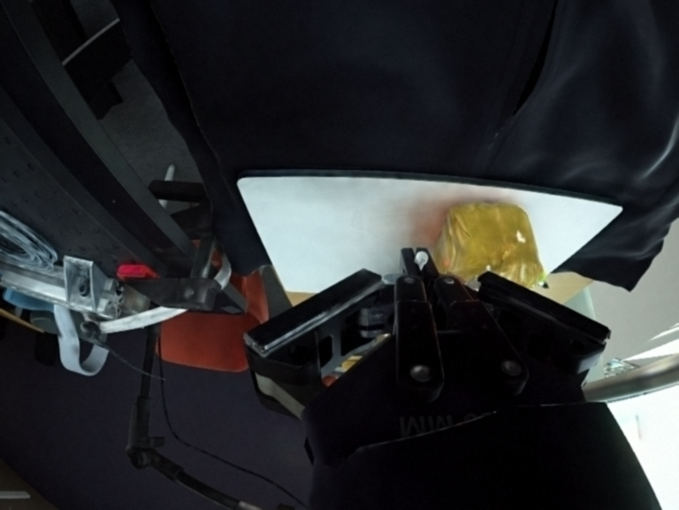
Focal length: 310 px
The distance between the lens and the coiled gray cable at (12, 232) is 153 millimetres.
Straight-line distance, the spot at pixel (131, 143) to the coiled gray cable at (12, 232): 1133 millimetres.
Seen from the camera, the spot at pixel (131, 143) lies at a depth of 1012 millimetres.
The camera sees the spot at pixel (289, 147) at a depth of 161 millimetres.
